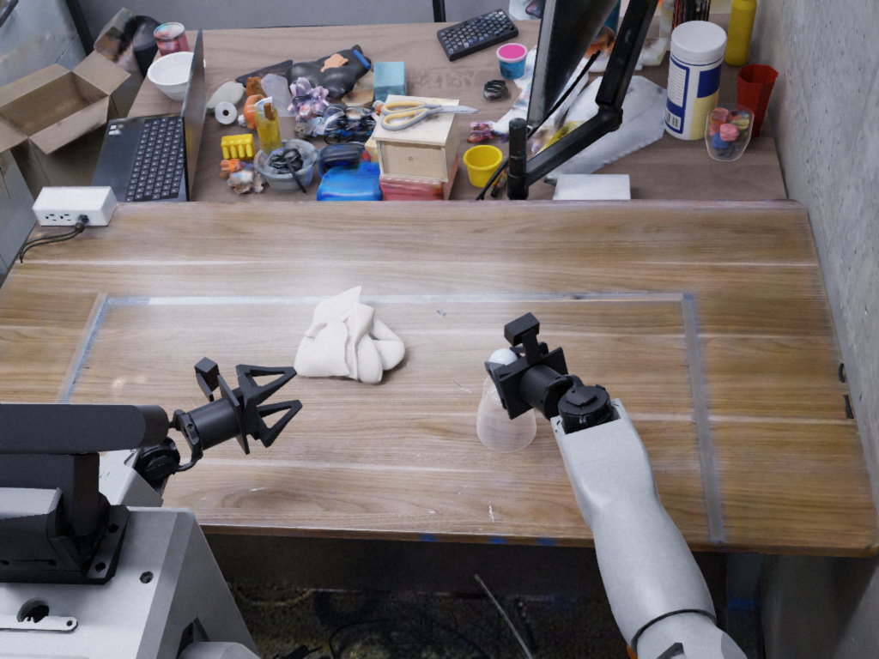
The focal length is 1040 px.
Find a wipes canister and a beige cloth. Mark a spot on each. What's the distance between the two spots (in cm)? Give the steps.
Wipes canister: pixel (694, 55), depth ≈ 204.6 cm
Beige cloth: pixel (336, 347), depth ≈ 169.1 cm
Offset across the image ≈ 88.1 cm
Depth offset = 204.6 - 169.1 = 35.5 cm
Straight-line distance = sqrt(offset across the image^2 + depth offset^2) = sqrt(88.1^2 + 35.5^2) = 95.0 cm
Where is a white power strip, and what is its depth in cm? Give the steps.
Pixel: (77, 200)
Opposite edges: (32, 206), (116, 206)
Span in the image = 116 - 32 = 84 px
True span ≈ 15.6 cm
Depth = focal length * true span / span in the image = 1040 * 15.6 / 84 = 193.1 cm
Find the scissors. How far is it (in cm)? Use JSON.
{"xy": [436, 109], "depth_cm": 202.3}
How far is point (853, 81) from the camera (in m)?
1.62
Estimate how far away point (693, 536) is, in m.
1.46
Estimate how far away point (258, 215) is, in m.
2.01
